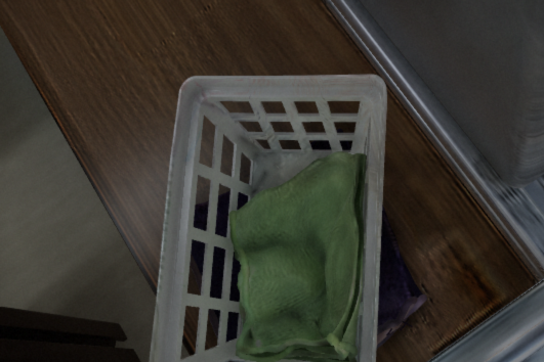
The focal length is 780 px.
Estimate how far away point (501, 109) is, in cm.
27.7
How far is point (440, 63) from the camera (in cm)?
32.2
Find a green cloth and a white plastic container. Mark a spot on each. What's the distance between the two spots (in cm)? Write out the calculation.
Green cloth: at (281, 296), depth ≈ 38.2 cm
White plastic container: at (368, 89), depth ≈ 36.3 cm
Difference in the image plane ≈ 10.7 cm
Depth difference = 38.2 − 36.3 = 1.9 cm
Straight-line distance = √(difference in the image plane² + depth difference²) = √(10.7² + 1.9²) = 10.9 cm
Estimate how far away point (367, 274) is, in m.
0.345
